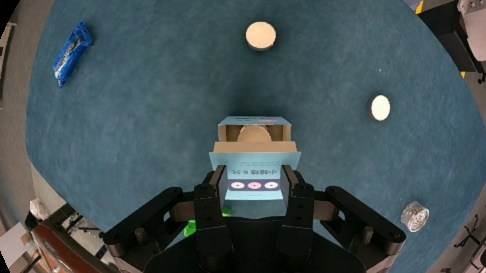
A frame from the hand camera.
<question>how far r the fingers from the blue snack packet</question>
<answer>The fingertips are 36.9 centimetres from the blue snack packet.</answer>
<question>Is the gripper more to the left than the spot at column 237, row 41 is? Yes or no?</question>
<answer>no</answer>
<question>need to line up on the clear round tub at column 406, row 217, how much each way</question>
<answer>Jog 31.8 centimetres to the right and 15.7 centimetres down.</answer>
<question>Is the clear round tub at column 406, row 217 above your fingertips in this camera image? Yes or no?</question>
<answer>No.</answer>
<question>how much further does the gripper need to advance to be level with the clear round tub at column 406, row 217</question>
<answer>Around 9.7 centimetres to go.</answer>
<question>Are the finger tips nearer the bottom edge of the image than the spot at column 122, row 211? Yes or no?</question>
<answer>No.</answer>
